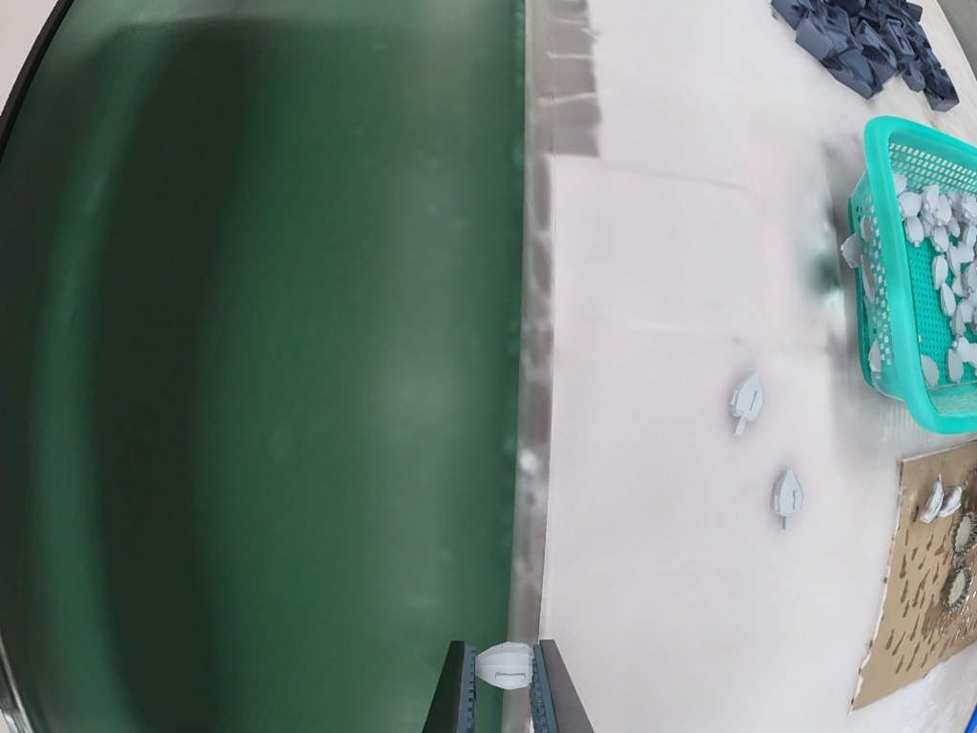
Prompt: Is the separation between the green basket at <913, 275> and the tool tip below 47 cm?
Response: Yes.

